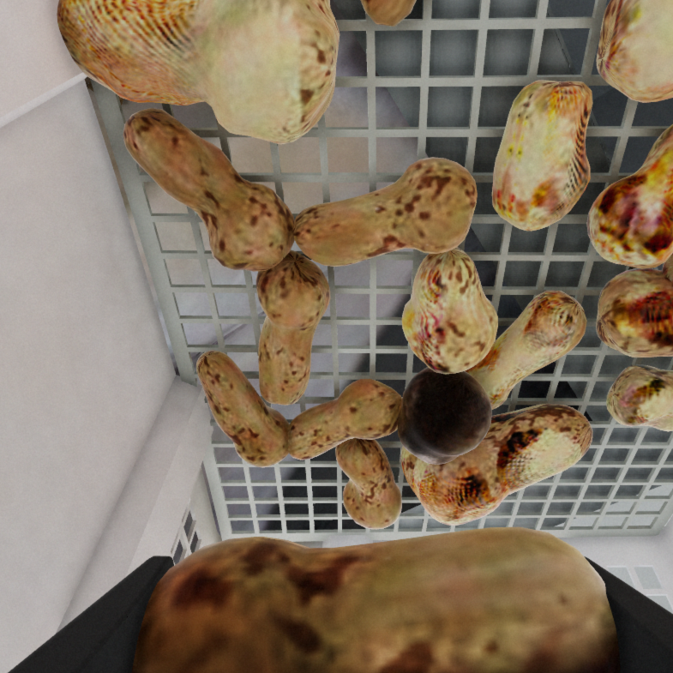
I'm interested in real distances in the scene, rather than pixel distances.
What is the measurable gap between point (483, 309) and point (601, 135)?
71 millimetres

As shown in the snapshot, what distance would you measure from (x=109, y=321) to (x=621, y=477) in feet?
0.907

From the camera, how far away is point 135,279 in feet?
0.793

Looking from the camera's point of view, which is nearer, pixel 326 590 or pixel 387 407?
pixel 326 590

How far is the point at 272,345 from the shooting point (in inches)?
9.18

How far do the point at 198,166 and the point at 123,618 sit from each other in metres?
0.159

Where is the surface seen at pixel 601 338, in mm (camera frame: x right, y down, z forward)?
(108, 2, 237)

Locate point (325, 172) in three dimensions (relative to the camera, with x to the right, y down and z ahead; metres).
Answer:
(-0.004, -0.059, 0.221)

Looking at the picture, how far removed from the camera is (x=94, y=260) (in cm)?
21.0

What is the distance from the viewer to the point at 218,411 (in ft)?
0.833

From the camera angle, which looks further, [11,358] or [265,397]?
[265,397]

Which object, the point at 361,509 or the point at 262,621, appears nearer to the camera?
the point at 262,621

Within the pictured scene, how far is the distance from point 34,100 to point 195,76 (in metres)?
0.043

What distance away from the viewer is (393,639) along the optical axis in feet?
0.211

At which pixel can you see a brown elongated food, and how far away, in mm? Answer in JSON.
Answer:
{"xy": [469, 635], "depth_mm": 63}

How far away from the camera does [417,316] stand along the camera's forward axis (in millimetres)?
229

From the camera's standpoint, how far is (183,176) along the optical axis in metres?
0.193

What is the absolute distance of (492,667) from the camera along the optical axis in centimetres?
6.2
